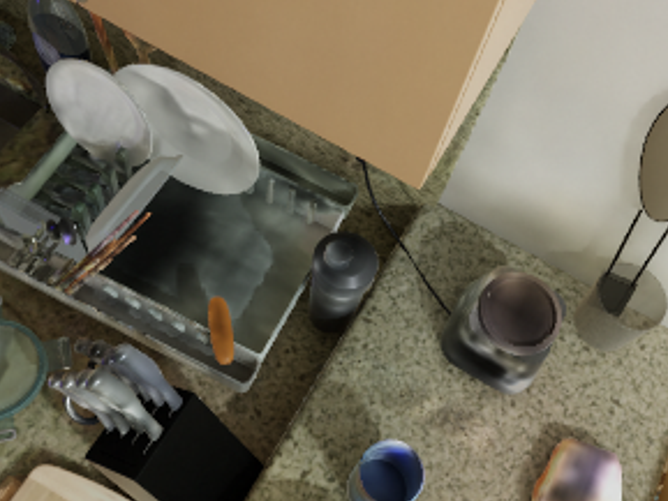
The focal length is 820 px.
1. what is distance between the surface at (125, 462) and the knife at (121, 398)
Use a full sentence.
The distance of the surface at (125, 462) from the knife at (121, 398) is about 0.102 metres.
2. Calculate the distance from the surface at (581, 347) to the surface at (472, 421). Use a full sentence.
As the crow flies, the surface at (581, 347) to the surface at (472, 421) is 0.221 metres.
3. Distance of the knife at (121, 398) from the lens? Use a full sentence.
Relative to the camera, the knife at (121, 398) sits at a depth of 0.964 metres.
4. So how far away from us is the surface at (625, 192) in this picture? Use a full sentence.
The z-distance from the camera to the surface at (625, 192) is 1.112 metres.
